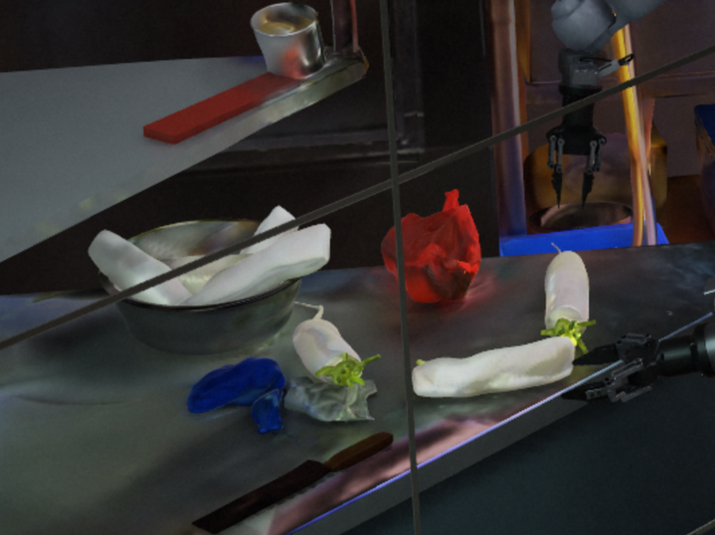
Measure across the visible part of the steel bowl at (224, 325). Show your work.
Real size ≈ 24.1 cm
Edges: (128, 331), (292, 311)
Size in the image = sqrt((292 - 128)^2 + (331 - 311)^2) = 165 px
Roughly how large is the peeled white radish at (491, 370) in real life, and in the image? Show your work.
Real size ≈ 23.1 cm
Edges: (413, 385), (573, 356)
Size in the image = sqrt((573 - 413)^2 + (385 - 356)^2) = 163 px
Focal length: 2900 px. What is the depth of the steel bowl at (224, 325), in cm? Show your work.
Distance = focal length * real size / size in the image = 2900 * 24.1 / 165 = 423.6 cm
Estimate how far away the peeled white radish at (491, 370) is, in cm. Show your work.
Distance = focal length * real size / size in the image = 2900 * 23.1 / 163 = 411.0 cm
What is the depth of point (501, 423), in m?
4.00
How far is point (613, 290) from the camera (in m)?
4.37
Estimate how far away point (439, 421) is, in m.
4.02
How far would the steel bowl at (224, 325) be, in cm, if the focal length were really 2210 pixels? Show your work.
Distance = focal length * real size / size in the image = 2210 * 24.1 / 165 = 322.8 cm
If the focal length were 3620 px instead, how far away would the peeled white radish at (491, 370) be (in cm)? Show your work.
Distance = focal length * real size / size in the image = 3620 * 23.1 / 163 = 513.0 cm
